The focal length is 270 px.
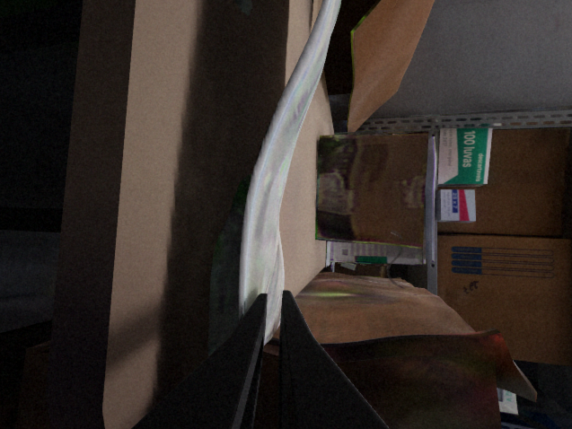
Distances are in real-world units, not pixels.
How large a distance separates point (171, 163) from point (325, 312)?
0.771ft

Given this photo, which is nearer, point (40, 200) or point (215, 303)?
point (215, 303)

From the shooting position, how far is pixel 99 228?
0.075m

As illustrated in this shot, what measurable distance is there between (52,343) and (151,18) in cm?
10.1

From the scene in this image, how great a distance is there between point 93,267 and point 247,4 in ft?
0.530

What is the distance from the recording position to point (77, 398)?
73mm

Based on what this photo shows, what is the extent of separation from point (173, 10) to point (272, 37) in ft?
0.431

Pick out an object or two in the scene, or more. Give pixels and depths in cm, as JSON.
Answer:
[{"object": "white strip", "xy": [322, 25], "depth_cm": 10.6}, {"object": "glove box", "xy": [459, 145], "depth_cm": 82.9}, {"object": "small white box", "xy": [459, 210], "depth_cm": 79.5}]

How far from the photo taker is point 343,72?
75.4cm

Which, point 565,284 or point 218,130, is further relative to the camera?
point 565,284

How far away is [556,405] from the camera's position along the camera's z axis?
113.1 centimetres

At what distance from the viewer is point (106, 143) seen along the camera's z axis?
7.7 centimetres

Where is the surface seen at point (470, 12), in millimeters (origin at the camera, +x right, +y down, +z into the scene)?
(662, -724, 965)

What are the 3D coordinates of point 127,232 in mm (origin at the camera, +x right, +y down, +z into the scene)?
(-46, 5, 77)

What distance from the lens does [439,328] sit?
9.20 inches

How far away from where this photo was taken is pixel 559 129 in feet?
2.659

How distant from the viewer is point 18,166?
0.631 m

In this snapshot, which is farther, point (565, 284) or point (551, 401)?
point (551, 401)
